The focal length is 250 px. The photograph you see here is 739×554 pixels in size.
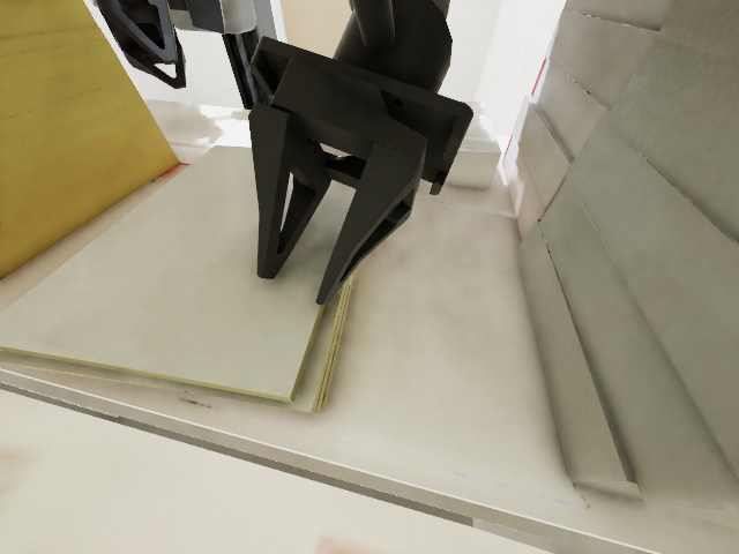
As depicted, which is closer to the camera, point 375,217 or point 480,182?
point 375,217

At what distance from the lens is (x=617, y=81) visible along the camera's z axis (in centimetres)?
13.8

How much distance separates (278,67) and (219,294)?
116mm

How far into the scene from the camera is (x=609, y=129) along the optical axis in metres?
0.130

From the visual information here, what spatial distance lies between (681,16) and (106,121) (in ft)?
1.250

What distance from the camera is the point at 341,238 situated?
115 millimetres

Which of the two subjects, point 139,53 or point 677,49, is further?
point 139,53

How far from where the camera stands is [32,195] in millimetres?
192

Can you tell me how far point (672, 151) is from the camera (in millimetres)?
96

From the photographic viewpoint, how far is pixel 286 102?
10.7 centimetres

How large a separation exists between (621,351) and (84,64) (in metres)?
0.404

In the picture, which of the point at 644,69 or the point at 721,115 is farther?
the point at 644,69

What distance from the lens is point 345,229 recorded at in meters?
0.114

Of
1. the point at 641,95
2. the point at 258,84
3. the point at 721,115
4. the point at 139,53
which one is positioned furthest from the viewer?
the point at 258,84

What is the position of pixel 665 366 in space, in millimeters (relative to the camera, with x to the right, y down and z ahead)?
(101, 30, 86)

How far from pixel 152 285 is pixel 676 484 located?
23.2cm

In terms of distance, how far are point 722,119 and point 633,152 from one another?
0.032m

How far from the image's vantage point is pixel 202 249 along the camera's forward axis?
0.161m

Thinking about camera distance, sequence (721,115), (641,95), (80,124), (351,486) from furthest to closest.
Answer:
(351,486), (80,124), (641,95), (721,115)

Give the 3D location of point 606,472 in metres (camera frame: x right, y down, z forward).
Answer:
(0.092, 0.076, 0.099)

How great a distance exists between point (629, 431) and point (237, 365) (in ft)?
0.525

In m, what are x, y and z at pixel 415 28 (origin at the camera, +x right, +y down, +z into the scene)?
(0.020, -0.109, 0.111)

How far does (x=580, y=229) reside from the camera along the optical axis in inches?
5.52
